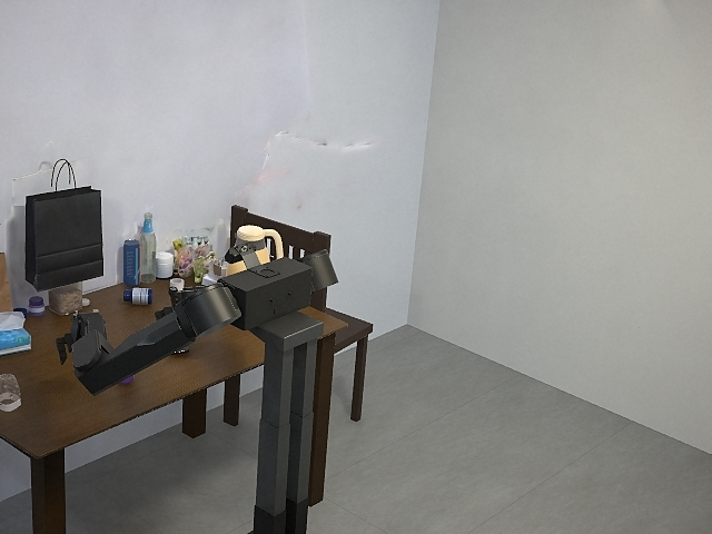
Of the blue drink can at (131, 272) and the point at (300, 477), the one nearer the lens is the point at (300, 477).
Of the point at (213, 304) and the clear bottle at (148, 250), the one sitting further away is the clear bottle at (148, 250).
As far as I can tell, the black paper bag at (55, 225) is 3.95 m from the camera.
The picture puts the point at (187, 259) at a depth of 4.48 m.
